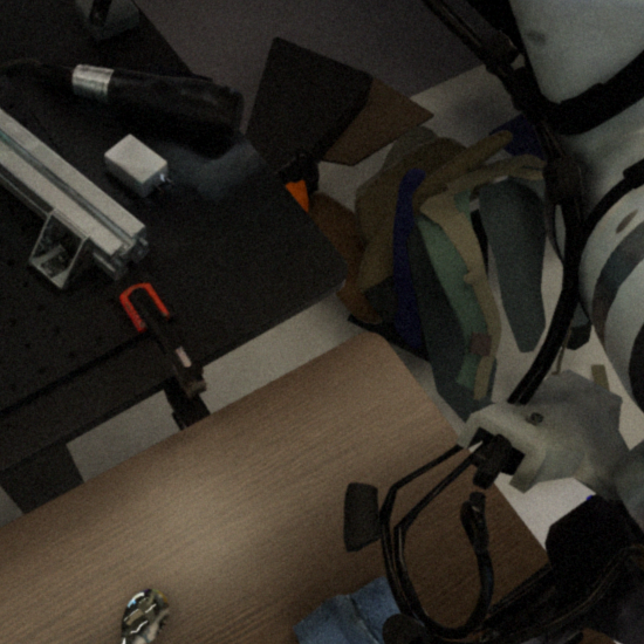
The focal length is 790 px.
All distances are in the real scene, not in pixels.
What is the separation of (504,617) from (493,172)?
892 mm

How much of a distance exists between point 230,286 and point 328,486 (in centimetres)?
18.6

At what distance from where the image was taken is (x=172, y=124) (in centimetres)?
74.6

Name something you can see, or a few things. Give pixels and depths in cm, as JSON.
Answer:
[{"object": "white charger", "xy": [139, 175], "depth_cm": 68.5}, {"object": "black cylinder", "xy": [120, 89], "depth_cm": 71.9}]

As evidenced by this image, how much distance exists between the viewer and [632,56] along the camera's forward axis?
34.9cm

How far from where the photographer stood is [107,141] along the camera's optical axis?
28.64 inches

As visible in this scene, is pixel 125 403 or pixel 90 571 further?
pixel 125 403

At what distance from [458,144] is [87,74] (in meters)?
0.824

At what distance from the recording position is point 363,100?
1.724m

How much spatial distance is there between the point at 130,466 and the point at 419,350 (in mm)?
924

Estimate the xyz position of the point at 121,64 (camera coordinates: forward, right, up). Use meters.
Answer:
(0.774, -0.197, 0.249)

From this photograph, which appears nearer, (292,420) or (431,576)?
(431,576)

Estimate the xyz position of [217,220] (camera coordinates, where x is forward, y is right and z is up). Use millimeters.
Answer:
(700, -94, 88)

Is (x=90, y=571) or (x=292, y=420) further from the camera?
(x=292, y=420)

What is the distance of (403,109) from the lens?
1.774 m

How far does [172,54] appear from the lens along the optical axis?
78.9 cm

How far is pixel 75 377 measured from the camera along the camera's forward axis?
610 millimetres

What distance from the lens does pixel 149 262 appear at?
26.38 inches
